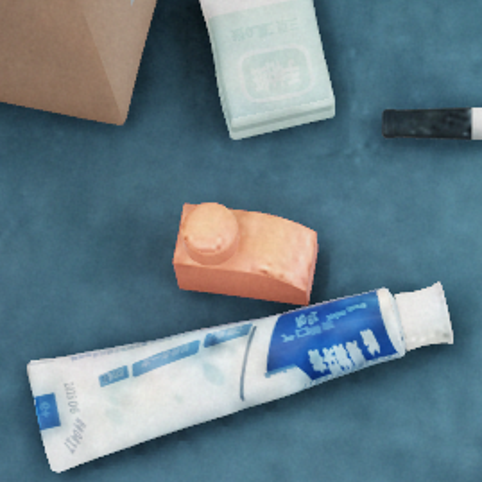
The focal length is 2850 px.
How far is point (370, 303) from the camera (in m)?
1.334
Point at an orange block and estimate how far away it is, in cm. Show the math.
Location: (287, 248)
Endpoints: (177, 243), (315, 261)
Apparent span = √((315 − 177)² + (261 − 243)²) = 139 px
Actual span ≈ 6.6 cm
Depth = focal length × actual span / apparent span = 2850 × 6.6 / 139 = 135.3 cm
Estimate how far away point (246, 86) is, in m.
1.380
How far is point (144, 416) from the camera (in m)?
1.326
